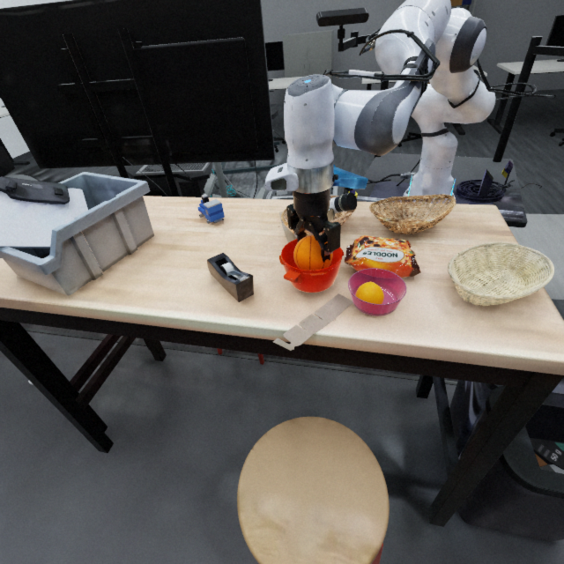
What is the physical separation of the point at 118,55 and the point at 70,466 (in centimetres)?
203.0

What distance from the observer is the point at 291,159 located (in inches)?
23.21

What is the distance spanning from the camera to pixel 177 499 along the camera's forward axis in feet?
4.43

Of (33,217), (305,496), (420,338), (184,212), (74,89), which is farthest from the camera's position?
(74,89)

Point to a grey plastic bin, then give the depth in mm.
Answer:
(103, 234), 851 mm

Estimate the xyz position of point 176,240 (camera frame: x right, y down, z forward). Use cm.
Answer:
(-31.7, -12.6, 98.7)

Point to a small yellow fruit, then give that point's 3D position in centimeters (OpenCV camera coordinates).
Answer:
(371, 291), at (18.1, 1.9, 66.1)

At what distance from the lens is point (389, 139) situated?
0.55 m

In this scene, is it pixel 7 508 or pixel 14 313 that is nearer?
pixel 14 313

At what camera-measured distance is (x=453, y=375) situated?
67.6cm

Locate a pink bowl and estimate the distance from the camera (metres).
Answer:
(387, 285), 0.732 metres

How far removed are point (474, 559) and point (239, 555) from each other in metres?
0.82

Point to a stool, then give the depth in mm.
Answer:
(304, 492), 712 mm

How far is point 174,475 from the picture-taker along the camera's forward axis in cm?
142.4

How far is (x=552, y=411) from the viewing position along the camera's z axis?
3.378 feet

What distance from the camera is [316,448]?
78.1 cm

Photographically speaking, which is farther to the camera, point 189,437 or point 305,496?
point 189,437

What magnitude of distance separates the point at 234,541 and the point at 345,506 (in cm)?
80.1

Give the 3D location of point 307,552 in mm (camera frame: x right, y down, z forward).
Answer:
(50, 523, 632)

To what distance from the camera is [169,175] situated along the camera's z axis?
6.744ft

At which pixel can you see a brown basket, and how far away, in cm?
(395, 225), 87.3 cm

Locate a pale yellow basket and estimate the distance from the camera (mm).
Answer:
[494,262], 762 mm

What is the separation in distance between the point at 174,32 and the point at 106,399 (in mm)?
1906
